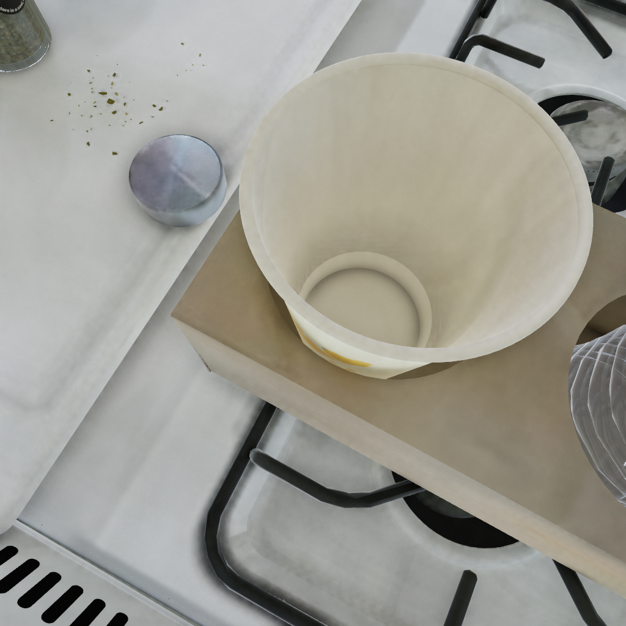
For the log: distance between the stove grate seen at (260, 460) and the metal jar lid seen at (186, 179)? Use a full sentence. The metal jar lid seen at (186, 179) lies at a distance from the stove grate seen at (260, 460) of about 13.5 centimeters.
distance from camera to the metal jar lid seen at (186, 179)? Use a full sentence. The distance from the camera to the metal jar lid seen at (186, 179) is 22.3 centimeters.
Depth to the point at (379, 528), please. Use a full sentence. From where the picture was taken, the point at (379, 528) is about 25.3 centimeters away.
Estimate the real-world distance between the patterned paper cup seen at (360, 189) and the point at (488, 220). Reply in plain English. Straight-line distance, the patterned paper cup seen at (360, 189) to the point at (488, 220): 4.9 centimeters.
